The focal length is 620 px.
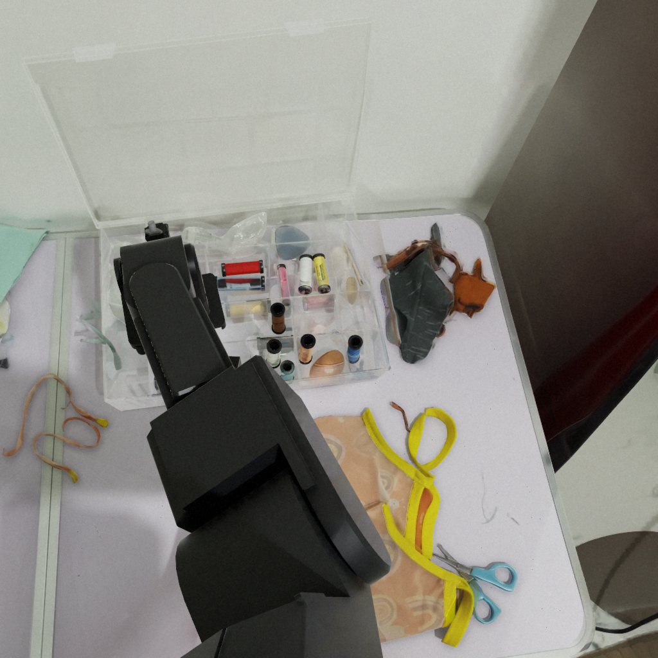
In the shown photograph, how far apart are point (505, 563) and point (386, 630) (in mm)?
155

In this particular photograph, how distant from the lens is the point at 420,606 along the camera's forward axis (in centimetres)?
68.3

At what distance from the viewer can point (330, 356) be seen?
0.777 m

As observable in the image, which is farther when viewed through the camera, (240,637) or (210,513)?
(210,513)

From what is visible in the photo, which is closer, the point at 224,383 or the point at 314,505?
the point at 314,505

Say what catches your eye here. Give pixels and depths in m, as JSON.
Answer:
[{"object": "orange-brown fabric scrap", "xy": [479, 292], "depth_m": 0.856}, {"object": "dark grey fabric scrap", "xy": [425, 302], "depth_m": 0.831}, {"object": "red cylinder", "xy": [232, 268], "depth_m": 0.831}, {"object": "blue handled scissors", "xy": [479, 572], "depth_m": 0.702}, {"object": "curling peach fabric strip", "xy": [104, 421], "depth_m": 0.747}]

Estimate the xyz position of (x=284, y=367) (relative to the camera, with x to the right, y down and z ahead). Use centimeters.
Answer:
(-5.5, 4.8, 76.4)

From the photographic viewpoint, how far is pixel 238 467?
0.393m

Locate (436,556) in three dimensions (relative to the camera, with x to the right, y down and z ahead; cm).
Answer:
(12.3, 26.0, 70.7)

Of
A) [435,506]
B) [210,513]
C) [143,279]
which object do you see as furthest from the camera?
[435,506]

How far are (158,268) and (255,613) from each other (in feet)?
0.995

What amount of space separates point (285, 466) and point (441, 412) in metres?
0.405

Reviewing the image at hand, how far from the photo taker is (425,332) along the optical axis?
0.821 metres

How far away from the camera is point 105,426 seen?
74.5 centimetres

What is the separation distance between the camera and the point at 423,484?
739mm

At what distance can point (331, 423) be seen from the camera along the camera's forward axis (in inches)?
30.13

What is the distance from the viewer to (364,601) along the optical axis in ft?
1.161

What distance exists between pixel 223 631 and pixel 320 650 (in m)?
0.039
